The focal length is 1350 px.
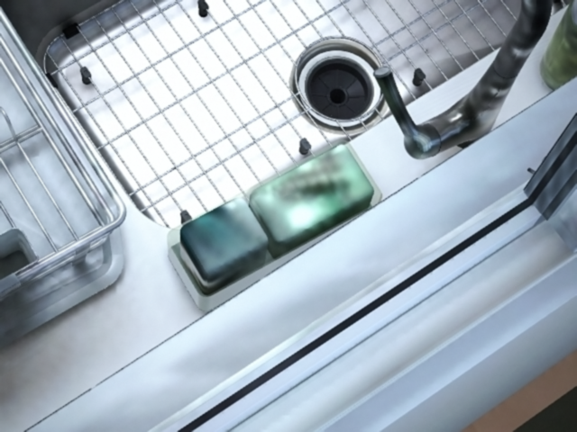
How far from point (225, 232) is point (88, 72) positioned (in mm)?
468

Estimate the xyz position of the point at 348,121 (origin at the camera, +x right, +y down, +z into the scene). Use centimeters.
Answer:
(7.6, -12.0, 172.0)

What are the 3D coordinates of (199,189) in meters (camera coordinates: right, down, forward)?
(-0.111, -0.033, 1.699)

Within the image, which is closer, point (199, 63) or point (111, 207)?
point (111, 207)

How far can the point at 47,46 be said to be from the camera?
67.87 inches

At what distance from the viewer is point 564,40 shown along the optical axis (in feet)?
4.632

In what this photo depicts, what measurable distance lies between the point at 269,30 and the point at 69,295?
1.725 ft

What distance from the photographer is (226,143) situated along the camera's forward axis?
1724mm

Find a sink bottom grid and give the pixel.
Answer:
(416,80)

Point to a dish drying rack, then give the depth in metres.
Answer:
(57, 260), 1.273 metres

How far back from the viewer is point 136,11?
1.741 m

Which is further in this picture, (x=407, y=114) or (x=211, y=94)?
(x=211, y=94)

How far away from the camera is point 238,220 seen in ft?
4.368

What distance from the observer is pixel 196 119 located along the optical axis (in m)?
1.731

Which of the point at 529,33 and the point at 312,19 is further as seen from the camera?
the point at 312,19

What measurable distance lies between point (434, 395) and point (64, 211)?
509 millimetres

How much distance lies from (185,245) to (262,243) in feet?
0.252

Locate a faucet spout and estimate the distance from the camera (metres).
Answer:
(535, 13), 1.195 metres

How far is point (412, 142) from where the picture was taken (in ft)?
4.541

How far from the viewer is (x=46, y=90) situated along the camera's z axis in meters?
1.326
